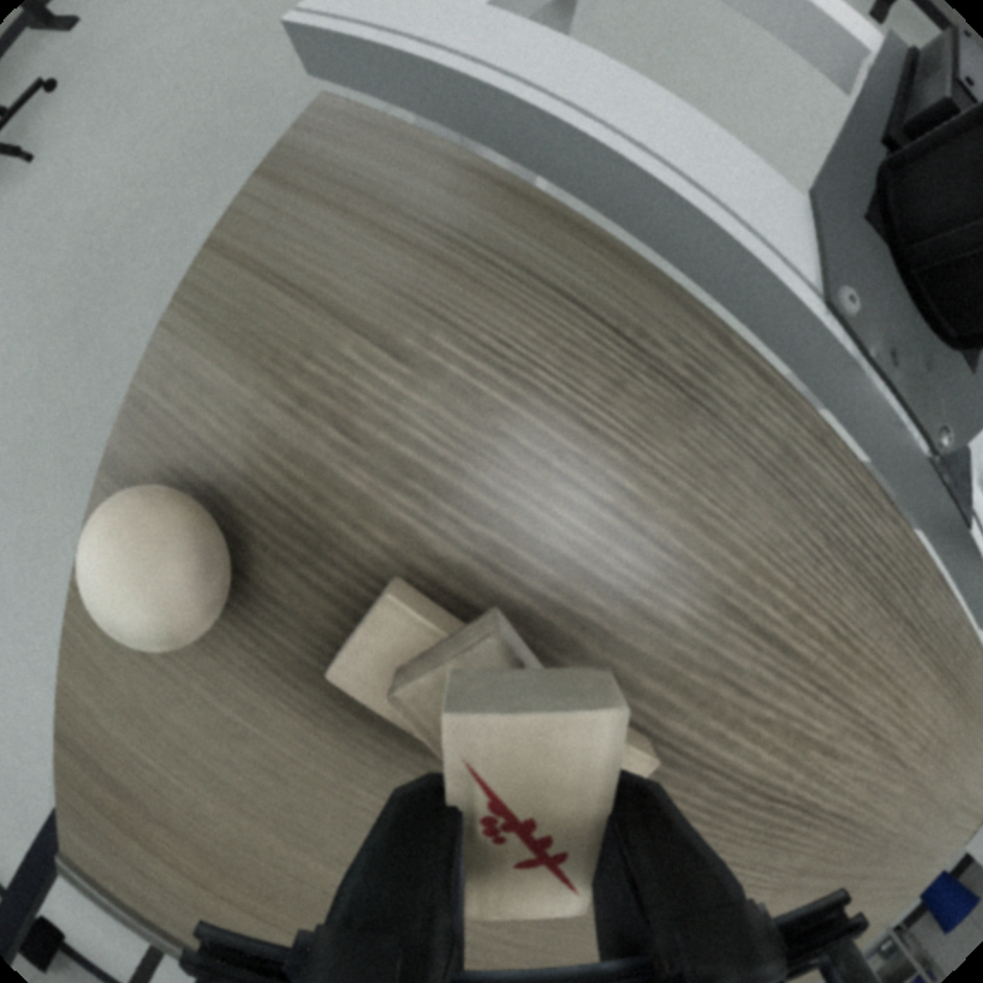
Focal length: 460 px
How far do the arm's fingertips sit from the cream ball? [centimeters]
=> 8.4 cm
